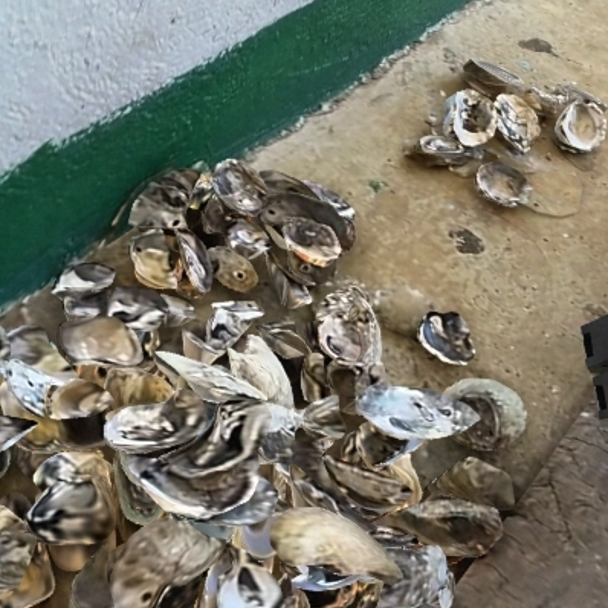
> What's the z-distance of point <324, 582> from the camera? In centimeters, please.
~47.2 centimetres.
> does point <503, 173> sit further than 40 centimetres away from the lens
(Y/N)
Y.
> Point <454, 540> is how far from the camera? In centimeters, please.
~52.7 centimetres.
